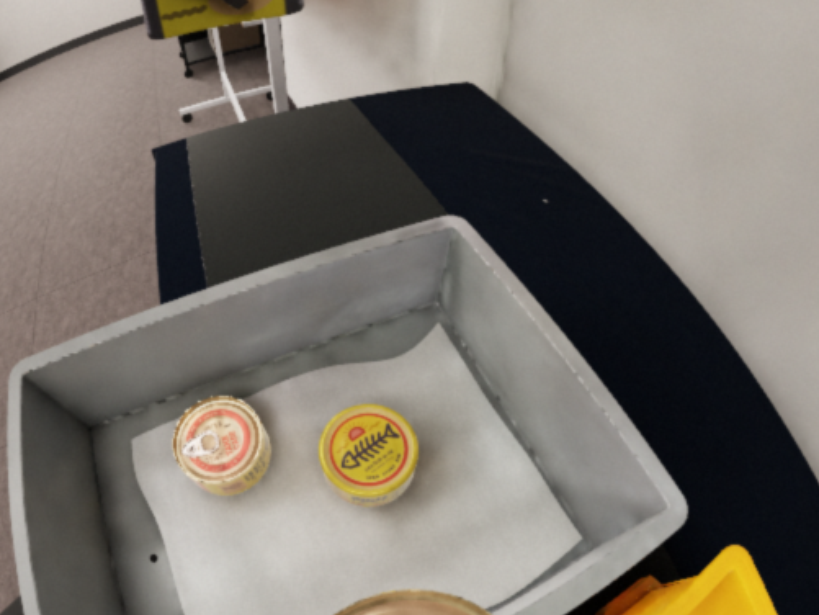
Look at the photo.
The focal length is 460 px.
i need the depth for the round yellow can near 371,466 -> 12.6 inches
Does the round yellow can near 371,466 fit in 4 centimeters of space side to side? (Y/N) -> N
